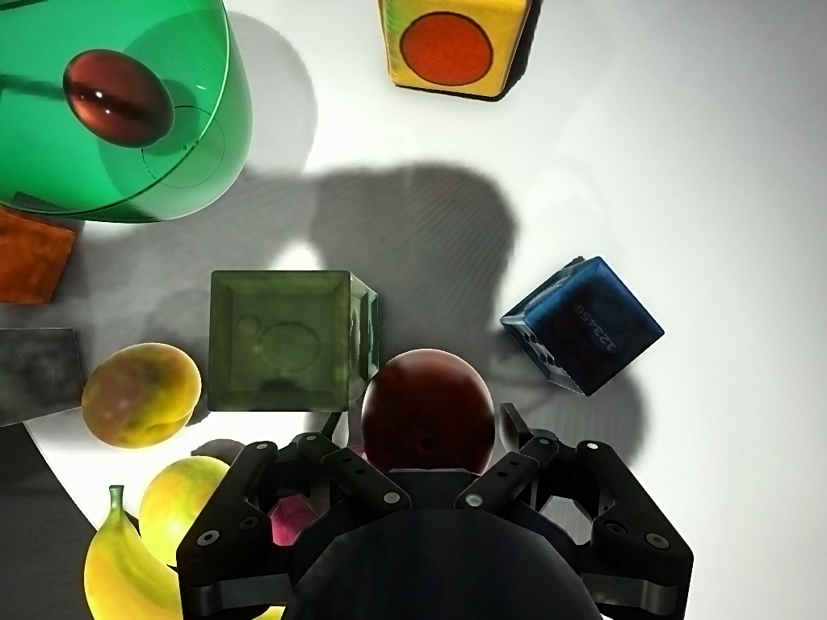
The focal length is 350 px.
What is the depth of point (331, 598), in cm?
6.3
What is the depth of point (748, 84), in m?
0.244
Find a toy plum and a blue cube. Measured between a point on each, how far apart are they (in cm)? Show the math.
Toy plum: pixel (128, 87), depth ≈ 20.1 cm
Blue cube: pixel (609, 324), depth ≈ 18.5 cm
Difference across the image ≈ 30.2 cm
Depth difference = 20.1 − 18.5 = 1.6 cm
Straight-line distance = √(difference across the image² + depth difference²) = √(30.2² + 1.6²) = 30.2 cm
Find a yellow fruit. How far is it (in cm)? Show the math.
Position in the image: (154, 381)
Opposite edges: (141, 343), (141, 448)
Size in the image = 448 − 343 = 105 px
Real size ≈ 5.9 cm
Depth = focal length × real size / size in the image = 350 × 5.9 / 105 = 19.7 cm
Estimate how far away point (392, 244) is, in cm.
24.1
